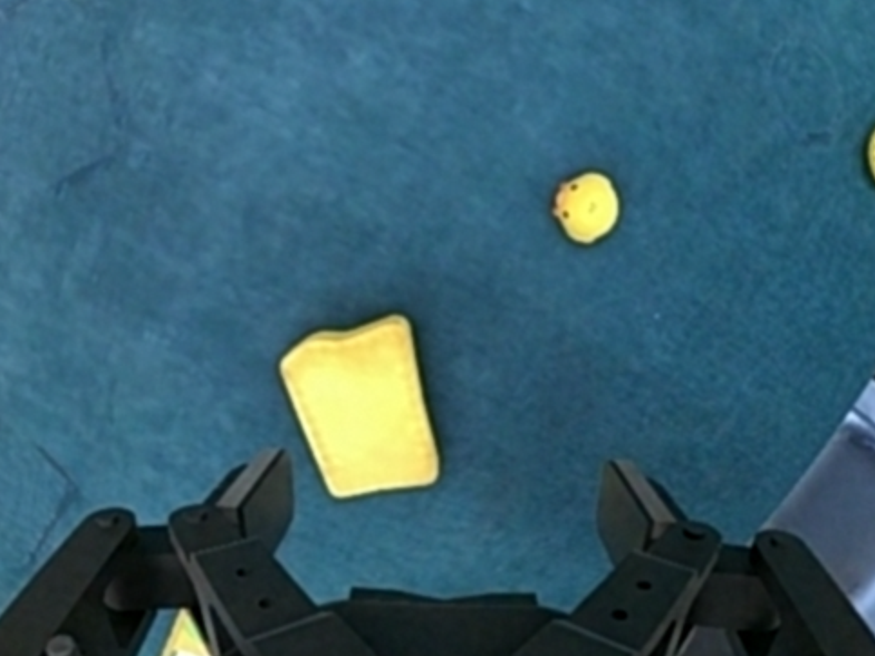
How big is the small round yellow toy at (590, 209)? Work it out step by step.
Actual size ≈ 3.1 cm
Opposite edges: (570, 182), (606, 231)
Size in the image = √((606 - 570)² + (231 - 182)²) = 61 px
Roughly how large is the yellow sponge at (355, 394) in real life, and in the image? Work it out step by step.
Actual size ≈ 9.7 cm
Opposite edges: (342, 330), (376, 489)
Size in the image = √((376 - 342)² + (489 - 330)²) = 163 px
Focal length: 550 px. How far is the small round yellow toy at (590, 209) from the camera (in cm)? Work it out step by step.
Depth = focal length × actual size / size in the image = 550 × 3.1 / 61 = 28.0 cm
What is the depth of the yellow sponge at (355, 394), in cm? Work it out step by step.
Depth = focal length × actual size / size in the image = 550 × 9.7 / 163 = 32.7 cm
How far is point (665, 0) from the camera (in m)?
0.254
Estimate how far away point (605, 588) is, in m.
0.077
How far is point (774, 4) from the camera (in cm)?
24.9
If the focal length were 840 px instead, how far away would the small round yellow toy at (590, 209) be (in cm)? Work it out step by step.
Depth = focal length × actual size / size in the image = 840 × 3.1 / 61 = 42.7 cm
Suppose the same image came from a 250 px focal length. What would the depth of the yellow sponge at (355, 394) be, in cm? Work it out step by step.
Depth = focal length × actual size / size in the image = 250 × 9.7 / 163 = 14.9 cm
